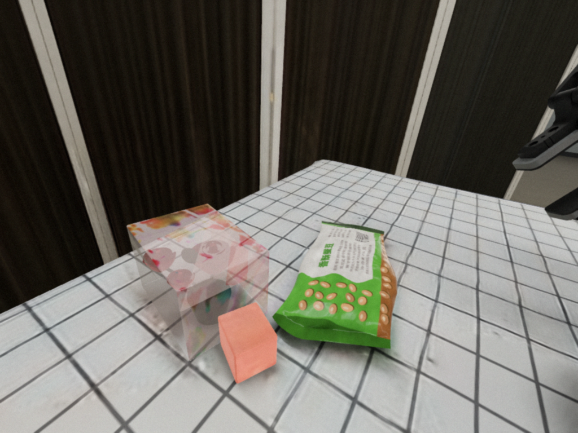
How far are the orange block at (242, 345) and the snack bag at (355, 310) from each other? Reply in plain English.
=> About 10.3 centimeters apart.
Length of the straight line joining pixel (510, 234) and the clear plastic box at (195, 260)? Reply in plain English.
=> Around 47.0 centimeters.
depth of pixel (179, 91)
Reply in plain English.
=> Pixel (179, 91) sits about 66.0 centimeters away.
